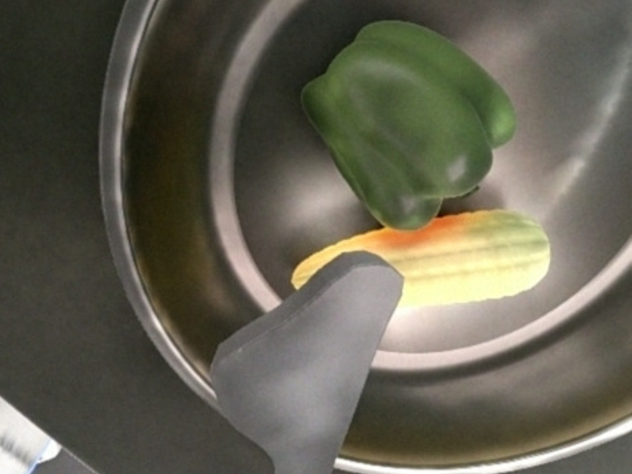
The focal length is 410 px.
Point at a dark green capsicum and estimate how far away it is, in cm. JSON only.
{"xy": [402, 147], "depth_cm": 11.1}
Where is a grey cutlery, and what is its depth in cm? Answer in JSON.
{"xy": [350, 300], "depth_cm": 7.1}
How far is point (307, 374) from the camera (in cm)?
7.9
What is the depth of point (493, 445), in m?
0.180
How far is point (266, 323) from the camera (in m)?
0.076
